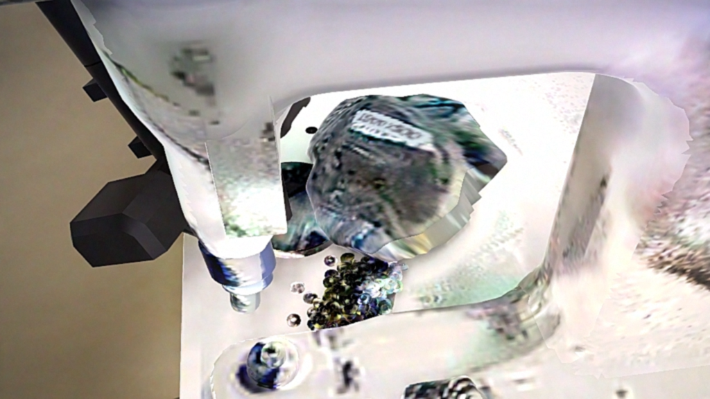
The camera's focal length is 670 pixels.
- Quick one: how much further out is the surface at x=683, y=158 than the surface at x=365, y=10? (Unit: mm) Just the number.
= 59
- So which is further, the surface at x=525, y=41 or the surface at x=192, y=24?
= surface at x=525, y=41
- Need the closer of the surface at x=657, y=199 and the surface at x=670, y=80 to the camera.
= surface at x=670, y=80
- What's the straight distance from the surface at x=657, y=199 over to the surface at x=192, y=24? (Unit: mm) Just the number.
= 195
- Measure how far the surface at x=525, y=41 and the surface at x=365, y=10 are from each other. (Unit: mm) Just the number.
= 53
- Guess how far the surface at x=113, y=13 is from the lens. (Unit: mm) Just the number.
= 174
